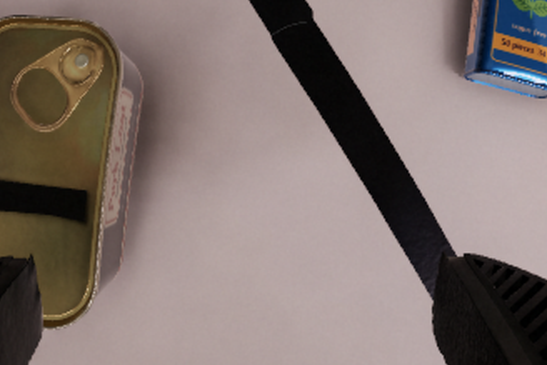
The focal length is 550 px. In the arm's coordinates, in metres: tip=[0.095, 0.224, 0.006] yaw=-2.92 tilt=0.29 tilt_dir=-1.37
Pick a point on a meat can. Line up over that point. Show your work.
Meat can: pixel (52, 140)
Where the gripper would land: (241, 241)
Error right in the picture ≈ -0.059 m
Error up in the picture ≈ 0.040 m
Picture right, in the arm's axes = (cos(yaw), sin(yaw)) = (cos(-2.92), sin(-2.92)) = (-0.976, -0.220)
Picture up, in the arm's axes = (-sin(yaw), cos(yaw)) = (0.220, -0.976)
Move = error right * picture right + error up * picture up = -0.059 * (-0.976, -0.220) + 0.040 * (0.220, -0.976) = (0.066, -0.026) m
Goal = tip + move = (0.095, 0.224) + (0.066, -0.026) = (0.161, 0.198) m
Length of the move = sqrt(0.066^2 + (-0.026)^2) = 0.071 m
Already lined up (within 0.02 m)? 0.071 >= 0.02, so no
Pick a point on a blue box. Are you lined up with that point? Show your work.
Blue box: pixel (516, 25)
Where the gripper would land: (241, 241)
Error right in the picture ≈ 0.106 m
Error up in the picture ≈ 0.086 m
Picture right, in the arm's axes = (cos(yaw), sin(yaw)) = (cos(-2.92), sin(-2.92)) = (-0.976, -0.220)
Picture up, in the arm's axes = (-sin(yaw), cos(yaw)) = (0.220, -0.976)
Move = error right * picture right + error up * picture up = 0.106 * (-0.976, -0.220) + 0.086 * (0.220, -0.976) = (-0.085, -0.107) m
Goal = tip + move = (0.095, 0.224) + (-0.085, -0.107) = (0.010, 0.117) m
Length of the move = sqrt((-0.085)^2 + (-0.107)^2) = 0.137 m
Lined up (within 0.02 m)? 0.137 >= 0.02, so no
